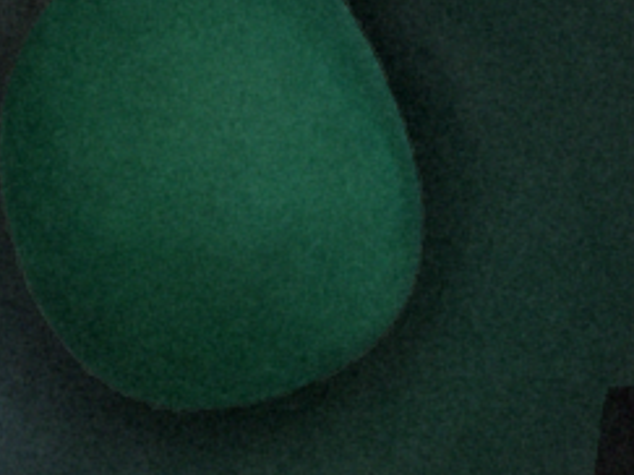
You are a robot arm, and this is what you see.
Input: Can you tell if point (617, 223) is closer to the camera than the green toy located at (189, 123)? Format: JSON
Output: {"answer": false}
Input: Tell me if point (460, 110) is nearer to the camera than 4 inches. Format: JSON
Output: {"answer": false}
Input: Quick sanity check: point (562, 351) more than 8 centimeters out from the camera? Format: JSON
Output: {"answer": true}
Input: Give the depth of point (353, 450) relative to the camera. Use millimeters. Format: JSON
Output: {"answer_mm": 206}
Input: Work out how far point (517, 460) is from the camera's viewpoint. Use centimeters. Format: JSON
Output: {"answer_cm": 19.0}
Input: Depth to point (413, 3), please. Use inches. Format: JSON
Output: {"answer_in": 8.5}
